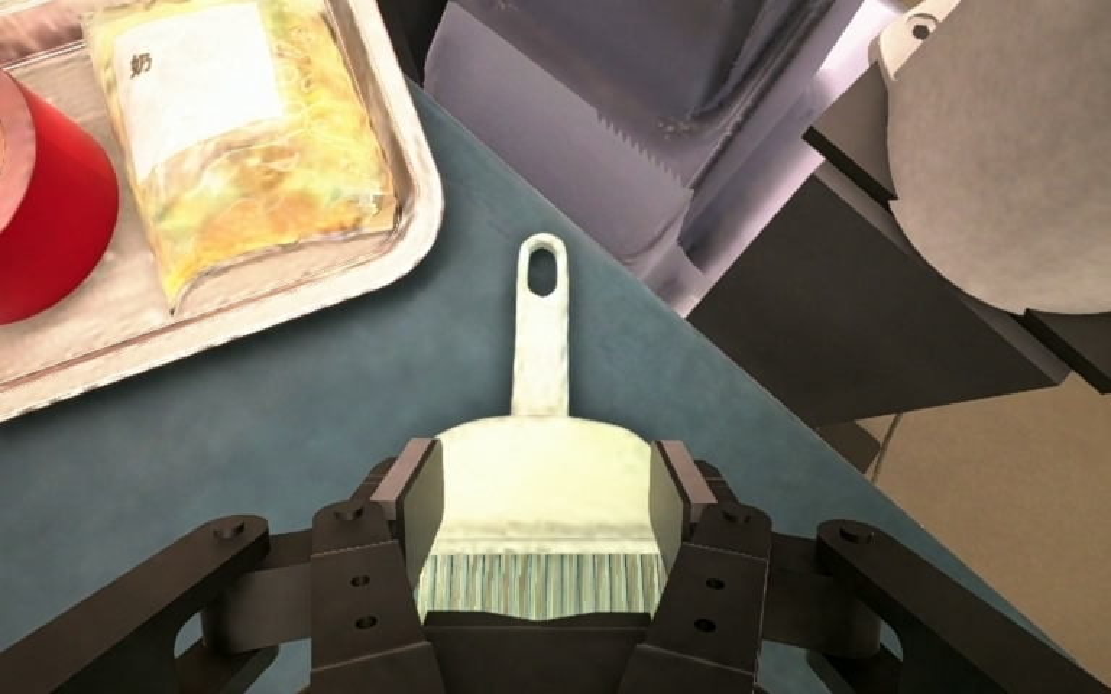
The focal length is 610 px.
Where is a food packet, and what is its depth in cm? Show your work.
Position in the image: (282, 136)
Opposite edges: (123, 165), (355, 92)
Size in the image = √((355 − 123)² + (165 − 92)²) = 243 px
Actual size ≈ 10.0 cm
Distance from the camera = focal length × actual size / size in the image = 610 × 10.0 / 243 = 25.1 cm
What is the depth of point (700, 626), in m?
0.073
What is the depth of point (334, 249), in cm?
27.0
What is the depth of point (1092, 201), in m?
0.208
